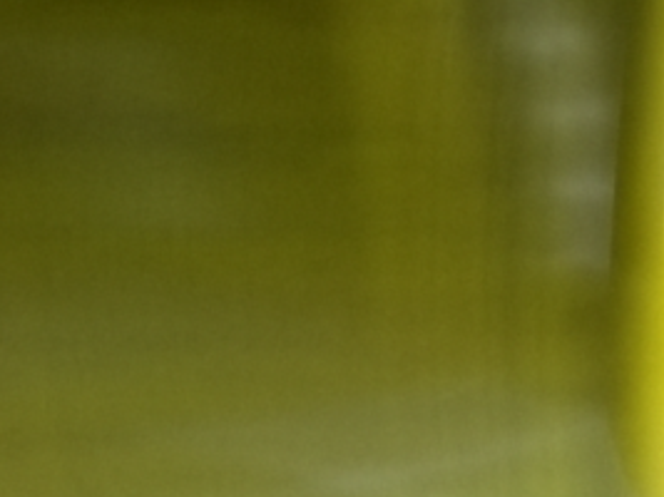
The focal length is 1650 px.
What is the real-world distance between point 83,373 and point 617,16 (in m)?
0.049

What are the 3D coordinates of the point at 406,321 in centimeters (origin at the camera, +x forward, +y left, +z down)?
(12.6, -0.6, 0.6)

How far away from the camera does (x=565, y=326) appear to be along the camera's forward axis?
0.416 feet

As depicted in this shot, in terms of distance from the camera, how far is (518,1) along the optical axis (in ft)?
0.393

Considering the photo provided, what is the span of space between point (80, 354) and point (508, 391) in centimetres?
3.3

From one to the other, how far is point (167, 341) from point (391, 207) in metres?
0.020

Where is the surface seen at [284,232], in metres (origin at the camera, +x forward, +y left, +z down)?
(0.123, 0.004, -0.001)

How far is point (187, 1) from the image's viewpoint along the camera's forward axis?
0.391 ft

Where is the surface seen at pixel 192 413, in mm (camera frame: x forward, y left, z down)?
(130, 11, 13)

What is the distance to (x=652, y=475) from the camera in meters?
0.137

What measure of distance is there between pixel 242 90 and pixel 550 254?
0.026 metres

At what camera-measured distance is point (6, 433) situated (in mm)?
130

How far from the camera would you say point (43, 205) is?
0.402ft

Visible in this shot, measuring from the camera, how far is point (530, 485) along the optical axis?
13.5 cm

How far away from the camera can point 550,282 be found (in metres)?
0.125

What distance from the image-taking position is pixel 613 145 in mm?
122

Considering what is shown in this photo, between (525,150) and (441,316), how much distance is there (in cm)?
1.4
